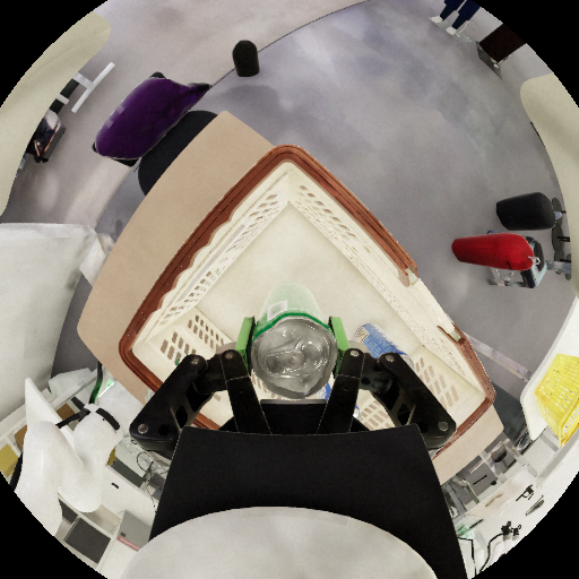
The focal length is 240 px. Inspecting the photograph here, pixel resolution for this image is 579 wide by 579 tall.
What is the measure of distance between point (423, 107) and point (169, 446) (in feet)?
6.121

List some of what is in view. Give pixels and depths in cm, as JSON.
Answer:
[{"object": "green drink can", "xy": [296, 320], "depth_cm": 12.7}, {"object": "cream shopping basket", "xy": [264, 251], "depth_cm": 36.7}, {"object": "black rounded block", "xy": [510, 215], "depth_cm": 102.7}]

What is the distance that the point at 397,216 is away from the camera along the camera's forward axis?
1203 mm

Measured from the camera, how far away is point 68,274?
1.108m

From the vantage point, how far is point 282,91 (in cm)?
106.3

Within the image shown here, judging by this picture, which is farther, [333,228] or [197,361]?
[333,228]

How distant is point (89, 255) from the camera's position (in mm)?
1116

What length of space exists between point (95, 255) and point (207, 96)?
1.215 meters

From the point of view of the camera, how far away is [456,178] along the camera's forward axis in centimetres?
114.6

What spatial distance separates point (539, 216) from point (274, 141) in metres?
1.666

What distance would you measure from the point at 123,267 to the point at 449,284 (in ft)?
5.314

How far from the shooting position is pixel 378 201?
119.0 centimetres

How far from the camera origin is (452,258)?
124.3 cm

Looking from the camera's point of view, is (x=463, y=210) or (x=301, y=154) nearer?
(x=301, y=154)

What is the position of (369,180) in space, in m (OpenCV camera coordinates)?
(0.445, -0.610, 1.168)

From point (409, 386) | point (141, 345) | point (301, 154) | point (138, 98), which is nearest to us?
point (409, 386)

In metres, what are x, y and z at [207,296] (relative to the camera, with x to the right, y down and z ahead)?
(-0.138, 0.012, 0.381)

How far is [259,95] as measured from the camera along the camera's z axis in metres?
1.068
